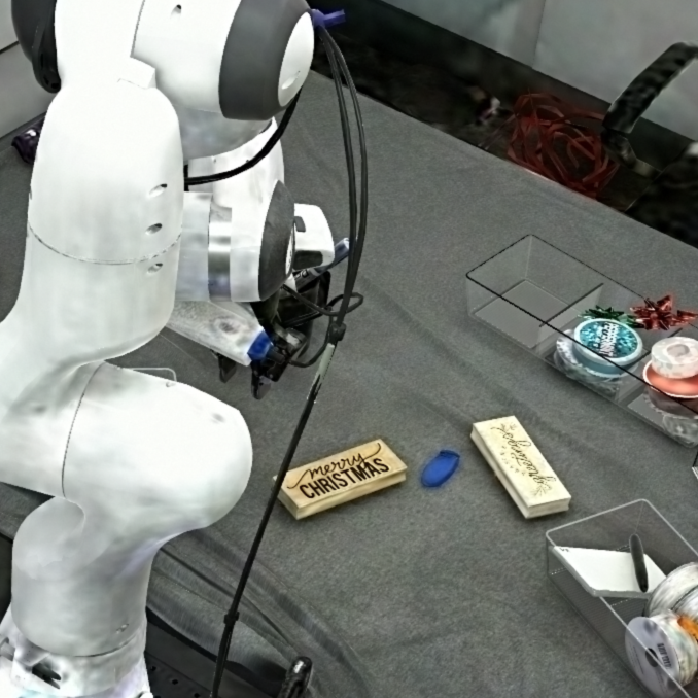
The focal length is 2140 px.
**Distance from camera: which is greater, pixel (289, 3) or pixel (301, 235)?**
In terms of distance to the camera, between pixel (289, 3) and pixel (301, 235) the larger belongs to pixel (301, 235).

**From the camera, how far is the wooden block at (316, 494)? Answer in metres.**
Seen from the camera, the wooden block at (316, 494) lies at a depth of 2.17 m.

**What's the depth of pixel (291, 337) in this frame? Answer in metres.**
The scene depth at pixel (291, 337) is 2.07 m.

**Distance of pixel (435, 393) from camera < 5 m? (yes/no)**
yes

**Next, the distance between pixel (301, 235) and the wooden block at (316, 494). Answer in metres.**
The straight-line distance between pixel (301, 235) and the wooden block at (316, 494) is 0.31 m.

